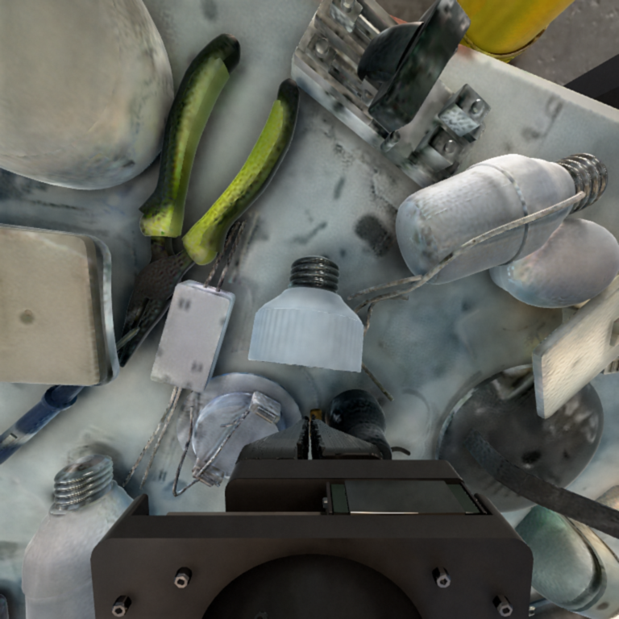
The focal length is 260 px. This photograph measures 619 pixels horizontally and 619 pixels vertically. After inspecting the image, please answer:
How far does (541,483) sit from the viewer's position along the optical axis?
143 millimetres

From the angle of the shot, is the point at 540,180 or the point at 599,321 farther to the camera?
the point at 599,321

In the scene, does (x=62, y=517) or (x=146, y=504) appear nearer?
(x=146, y=504)

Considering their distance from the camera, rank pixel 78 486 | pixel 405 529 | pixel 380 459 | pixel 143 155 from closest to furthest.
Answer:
pixel 405 529, pixel 380 459, pixel 143 155, pixel 78 486

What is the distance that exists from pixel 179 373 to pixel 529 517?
297mm

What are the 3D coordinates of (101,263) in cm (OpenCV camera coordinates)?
(-9.2, -2.0, 11.2)

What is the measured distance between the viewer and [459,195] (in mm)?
105

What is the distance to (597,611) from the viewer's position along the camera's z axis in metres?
0.179

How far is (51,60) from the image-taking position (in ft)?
0.265

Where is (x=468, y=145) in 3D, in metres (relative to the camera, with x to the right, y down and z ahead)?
(0.079, -0.081, 0.126)

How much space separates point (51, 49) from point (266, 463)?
147 mm

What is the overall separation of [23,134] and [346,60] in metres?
0.127

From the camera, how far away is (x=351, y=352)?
0.108 meters

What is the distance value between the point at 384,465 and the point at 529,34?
1088 mm

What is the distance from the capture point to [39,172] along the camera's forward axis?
0.099 metres

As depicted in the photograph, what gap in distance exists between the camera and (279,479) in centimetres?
7.5

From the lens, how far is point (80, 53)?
0.083 m
